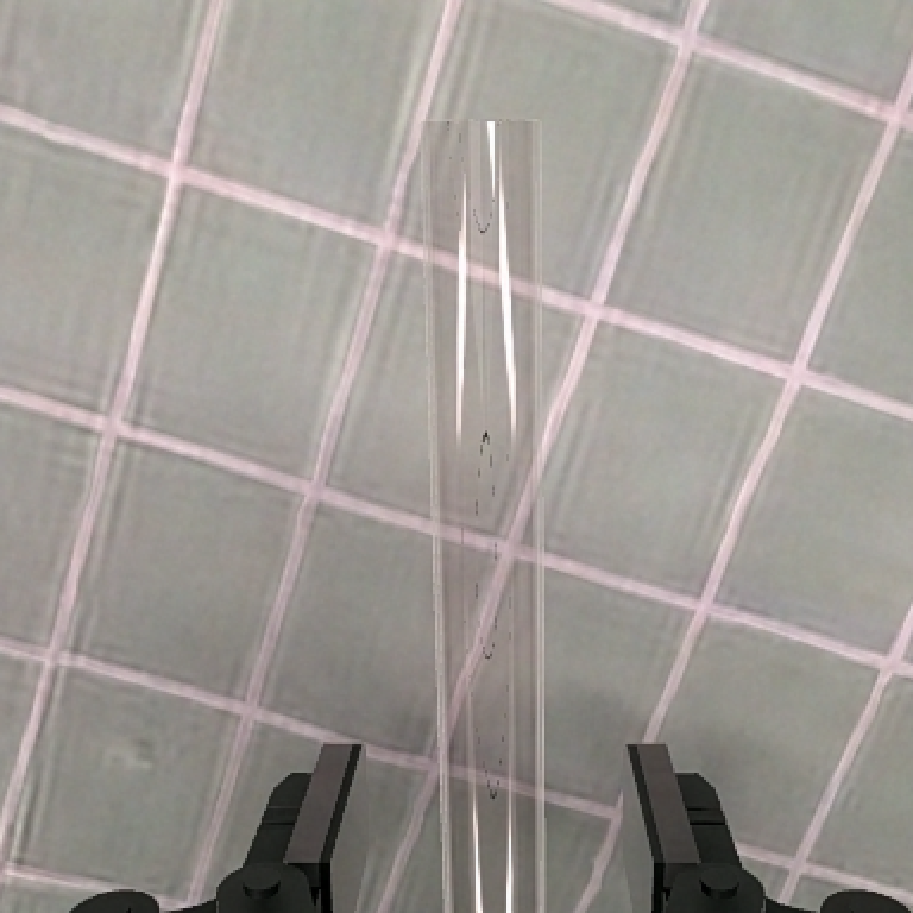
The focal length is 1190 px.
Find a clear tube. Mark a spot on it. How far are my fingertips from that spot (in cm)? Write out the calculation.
Where the fingertips would meet: pixel (494, 807), depth ≈ 19.9 cm
Clear tube: pixel (495, 712), depth ≈ 21.1 cm
Forward = object depth - fingertip depth = 21.1 - 19.9 = 1.2 cm
Right of the fingertips ≈ 0.0 cm
Down from the fingertips ≈ -1.3 cm
Distance = √(forward² + right² + down²) = √(1.2² + 0.0² + (-1.3)²) = 1.8 cm
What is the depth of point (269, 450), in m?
0.218
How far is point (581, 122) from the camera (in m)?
0.204
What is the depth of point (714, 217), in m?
0.209
